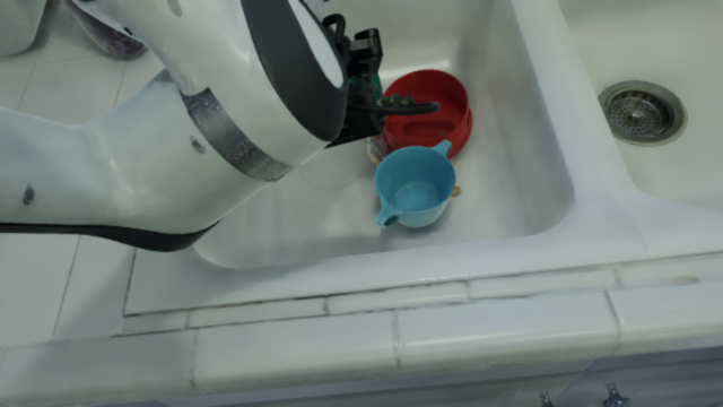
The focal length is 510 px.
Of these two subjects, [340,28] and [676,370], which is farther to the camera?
[676,370]

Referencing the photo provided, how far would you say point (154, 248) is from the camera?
0.325 metres

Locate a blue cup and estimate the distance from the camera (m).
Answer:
(427,191), 0.673 m

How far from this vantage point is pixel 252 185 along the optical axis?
0.311 m

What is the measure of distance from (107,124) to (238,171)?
8.5cm

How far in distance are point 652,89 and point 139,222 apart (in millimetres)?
706

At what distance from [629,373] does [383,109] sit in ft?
1.441

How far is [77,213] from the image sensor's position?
0.863ft

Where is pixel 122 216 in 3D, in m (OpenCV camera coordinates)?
(-0.137, 0.007, 0.292)

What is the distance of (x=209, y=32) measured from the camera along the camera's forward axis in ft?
0.863

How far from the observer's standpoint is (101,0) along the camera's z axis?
0.256 metres

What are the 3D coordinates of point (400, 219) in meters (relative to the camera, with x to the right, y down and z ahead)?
(0.048, 0.020, 0.626)

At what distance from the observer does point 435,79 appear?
0.709m

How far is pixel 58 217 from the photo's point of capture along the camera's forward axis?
0.832 feet

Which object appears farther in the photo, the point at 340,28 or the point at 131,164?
the point at 340,28

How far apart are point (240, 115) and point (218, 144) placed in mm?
21

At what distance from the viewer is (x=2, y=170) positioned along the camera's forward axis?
0.220m

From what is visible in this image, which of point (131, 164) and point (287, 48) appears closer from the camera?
point (287, 48)
